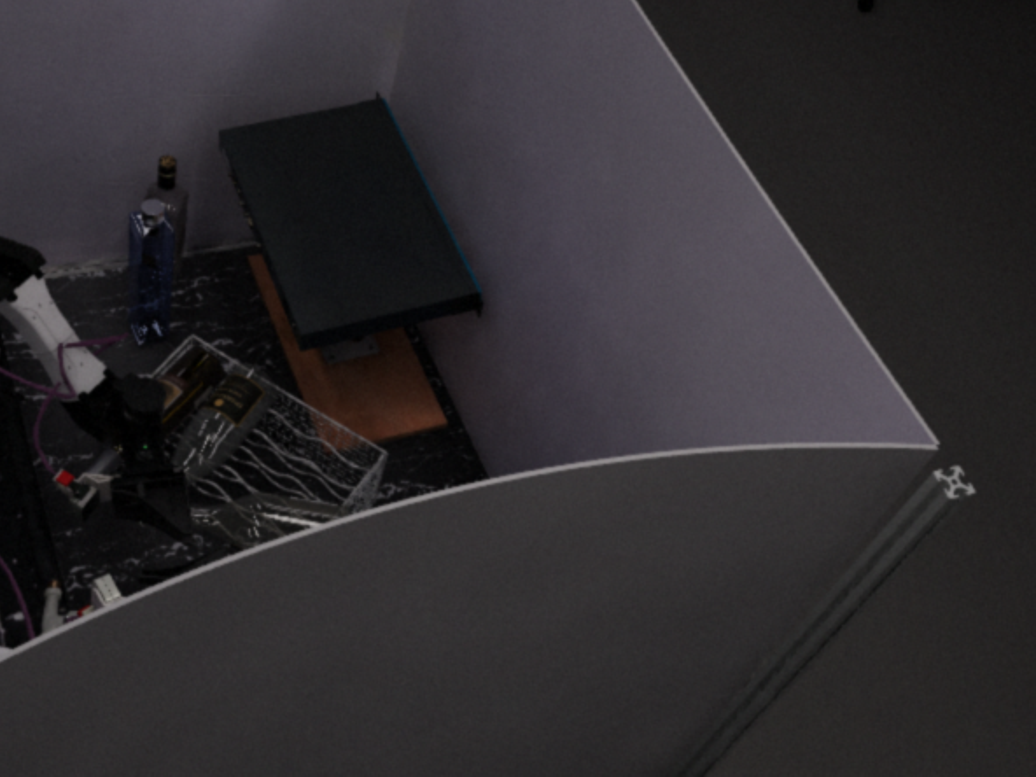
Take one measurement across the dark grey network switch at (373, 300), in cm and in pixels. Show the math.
Actual size ≈ 56.9 cm
Endpoints: (299, 114), (426, 432)
Apparent size = √((426 − 299)² + (432 − 114)²) = 342 px
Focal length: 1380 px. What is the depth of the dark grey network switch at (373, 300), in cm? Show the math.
Distance from the camera = focal length × actual size ÷ apparent size = 1380 × 56.9 ÷ 342 = 229.6 cm
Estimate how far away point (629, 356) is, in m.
1.760
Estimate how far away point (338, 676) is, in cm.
138.6
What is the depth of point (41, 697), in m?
1.119
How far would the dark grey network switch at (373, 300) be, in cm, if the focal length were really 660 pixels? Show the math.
Distance from the camera = focal length × actual size ÷ apparent size = 660 × 56.9 ÷ 342 = 109.8 cm
